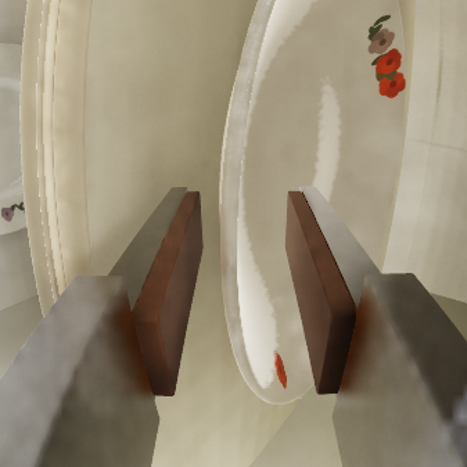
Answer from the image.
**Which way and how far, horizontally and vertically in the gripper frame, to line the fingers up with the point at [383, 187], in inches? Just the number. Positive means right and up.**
(+3.7, -1.3)

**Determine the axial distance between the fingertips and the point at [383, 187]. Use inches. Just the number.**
5.5

